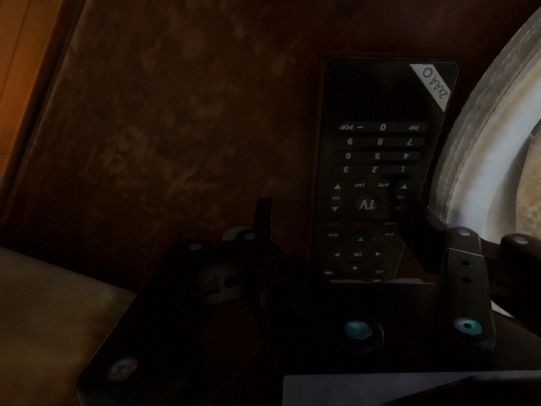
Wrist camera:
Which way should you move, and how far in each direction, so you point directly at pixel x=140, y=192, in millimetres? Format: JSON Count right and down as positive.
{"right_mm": -109, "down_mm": -4}
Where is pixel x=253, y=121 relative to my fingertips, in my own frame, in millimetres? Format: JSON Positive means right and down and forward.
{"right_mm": -41, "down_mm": -46, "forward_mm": 11}
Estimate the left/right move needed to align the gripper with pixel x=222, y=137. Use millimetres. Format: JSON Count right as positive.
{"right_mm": -58}
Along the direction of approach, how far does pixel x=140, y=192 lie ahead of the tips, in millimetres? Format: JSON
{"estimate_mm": 23}
